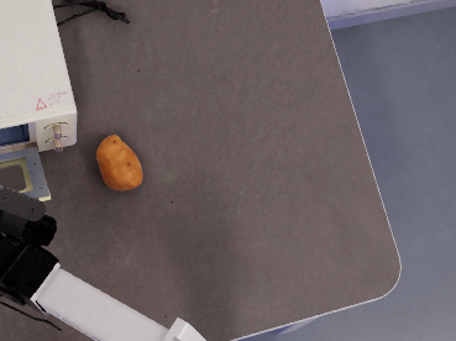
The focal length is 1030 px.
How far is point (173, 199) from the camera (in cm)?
177.5
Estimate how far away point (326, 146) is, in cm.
186.2
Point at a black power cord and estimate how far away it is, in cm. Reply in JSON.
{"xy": [114, 15], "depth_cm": 180.5}
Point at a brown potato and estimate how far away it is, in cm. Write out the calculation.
Position in the image: (127, 169)
Endpoints: (105, 138), (130, 189)
Apparent size = √((130 − 105)² + (189 − 138)²) = 57 px
True size ≈ 9.7 cm
Depth = focal length × true size ÷ apparent size = 1030 × 9.7 ÷ 57 = 175.3 cm
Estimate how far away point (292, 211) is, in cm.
181.2
